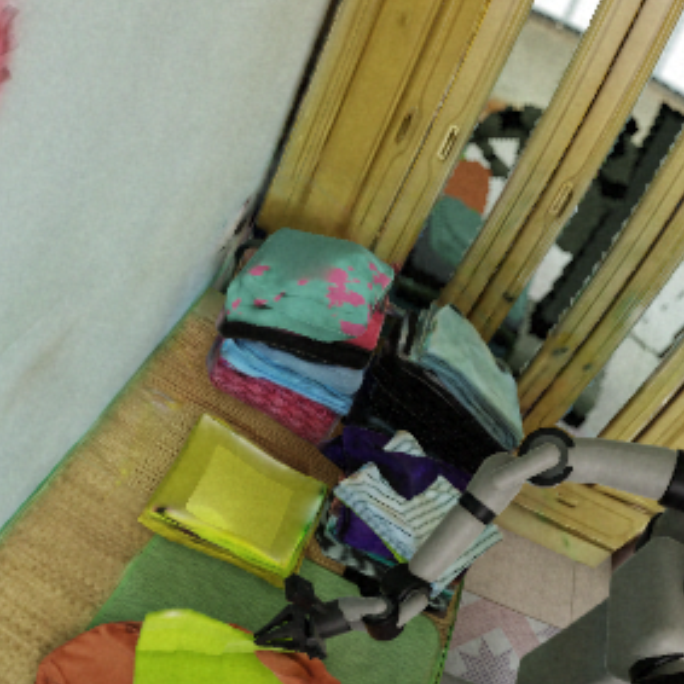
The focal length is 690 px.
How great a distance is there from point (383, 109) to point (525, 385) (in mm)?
836

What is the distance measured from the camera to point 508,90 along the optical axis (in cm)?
139.6

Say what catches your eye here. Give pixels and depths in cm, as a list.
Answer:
- yellow wooden wardrobe (371, 61): 143.2 cm
- black folded garment (308, 344): 143.7 cm

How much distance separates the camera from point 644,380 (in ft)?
5.661

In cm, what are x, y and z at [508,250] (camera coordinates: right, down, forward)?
(40.8, -21.3, 163.6)

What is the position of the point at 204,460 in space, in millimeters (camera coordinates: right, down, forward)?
(-271, 242, 1358)

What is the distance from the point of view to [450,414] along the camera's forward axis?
148.5 cm

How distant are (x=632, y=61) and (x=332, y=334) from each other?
86.6 cm

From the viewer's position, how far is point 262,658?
3.514 ft

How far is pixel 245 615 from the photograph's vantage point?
1181 millimetres

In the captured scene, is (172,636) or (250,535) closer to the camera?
(172,636)

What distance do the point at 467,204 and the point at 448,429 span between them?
51.8 centimetres

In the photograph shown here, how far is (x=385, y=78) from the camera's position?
1.442m

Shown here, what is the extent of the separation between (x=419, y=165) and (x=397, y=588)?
954 millimetres

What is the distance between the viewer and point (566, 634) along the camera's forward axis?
1.061m

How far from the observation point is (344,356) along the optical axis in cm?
147.2

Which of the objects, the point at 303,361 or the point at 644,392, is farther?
the point at 644,392

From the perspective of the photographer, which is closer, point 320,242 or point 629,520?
point 320,242
